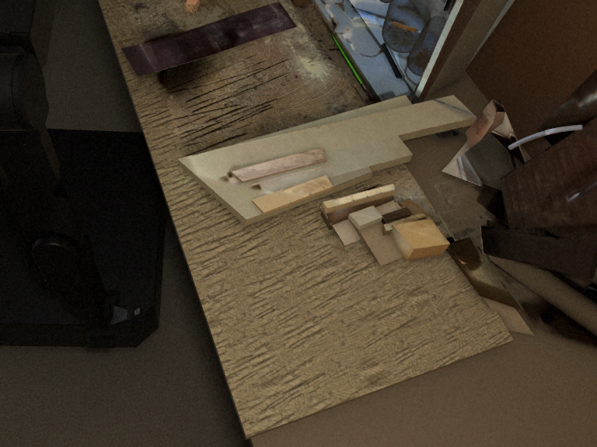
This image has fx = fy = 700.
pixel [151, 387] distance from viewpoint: 203 centimeters
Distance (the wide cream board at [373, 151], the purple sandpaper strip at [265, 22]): 45 centimeters
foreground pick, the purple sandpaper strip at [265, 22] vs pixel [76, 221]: Pixel [76, 221]
